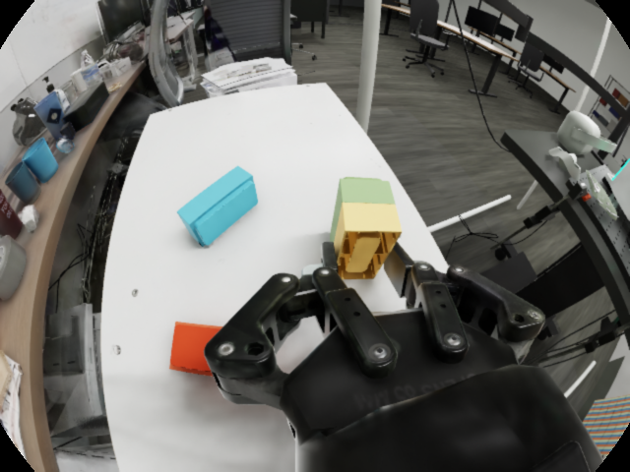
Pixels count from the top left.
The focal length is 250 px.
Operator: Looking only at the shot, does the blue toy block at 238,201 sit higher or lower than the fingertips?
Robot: higher
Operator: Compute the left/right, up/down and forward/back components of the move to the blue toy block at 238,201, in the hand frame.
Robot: left by 8.8 cm, up by 2.8 cm, forward by 3.8 cm
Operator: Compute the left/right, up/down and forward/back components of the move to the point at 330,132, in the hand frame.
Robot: left by 0.7 cm, up by 8.2 cm, forward by 15.8 cm
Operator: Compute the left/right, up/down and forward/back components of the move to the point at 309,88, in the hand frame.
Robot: left by 3.1 cm, up by 15.7 cm, forward by 26.3 cm
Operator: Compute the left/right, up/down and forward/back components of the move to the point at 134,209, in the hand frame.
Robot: left by 21.0 cm, up by 2.0 cm, forward by 5.9 cm
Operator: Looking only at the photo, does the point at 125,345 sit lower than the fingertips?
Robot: yes
